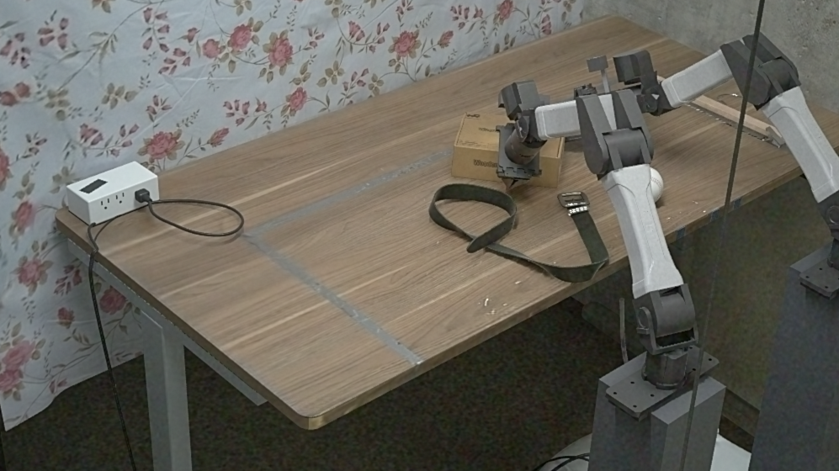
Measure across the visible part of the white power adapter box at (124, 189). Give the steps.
Physical size ≈ 16.1 cm
Endpoints: (68, 210), (157, 178)
Apparent size = √((157 − 68)² + (210 − 178)²) = 95 px
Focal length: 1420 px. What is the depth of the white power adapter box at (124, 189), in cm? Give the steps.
Depth = focal length × physical size / apparent size = 1420 × 16.1 / 95 = 240.7 cm
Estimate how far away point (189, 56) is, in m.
2.550
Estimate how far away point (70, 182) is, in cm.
250.3
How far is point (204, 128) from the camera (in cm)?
265.1
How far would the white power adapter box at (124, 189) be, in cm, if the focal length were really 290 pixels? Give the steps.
Depth = focal length × physical size / apparent size = 290 × 16.1 / 95 = 49.1 cm
